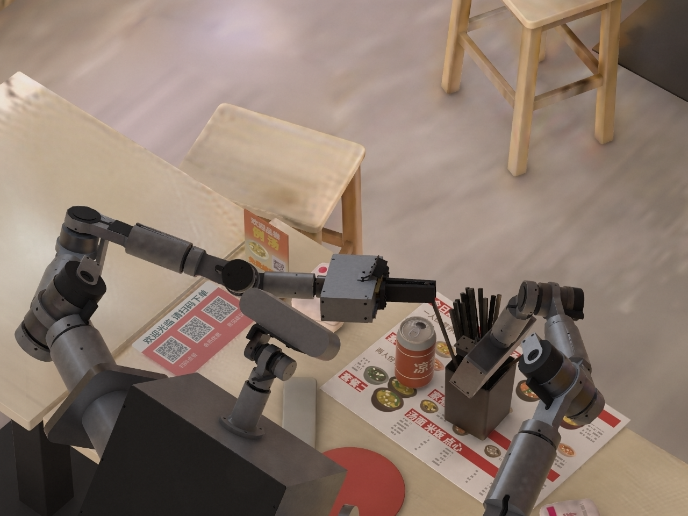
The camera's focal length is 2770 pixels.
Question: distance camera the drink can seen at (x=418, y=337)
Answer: The depth is 4.5 meters.

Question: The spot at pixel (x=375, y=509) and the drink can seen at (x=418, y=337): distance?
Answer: Estimated: 0.3 meters.

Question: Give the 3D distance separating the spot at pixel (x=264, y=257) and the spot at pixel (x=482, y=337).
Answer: ~0.6 meters

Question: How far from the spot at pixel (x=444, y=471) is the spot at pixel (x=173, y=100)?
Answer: About 1.9 meters.

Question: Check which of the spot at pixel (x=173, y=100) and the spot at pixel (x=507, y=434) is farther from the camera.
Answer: The more distant is the spot at pixel (x=173, y=100).

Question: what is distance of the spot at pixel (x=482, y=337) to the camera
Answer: Estimated at 4.3 meters.

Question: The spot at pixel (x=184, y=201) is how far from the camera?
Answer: Depth: 4.9 meters.

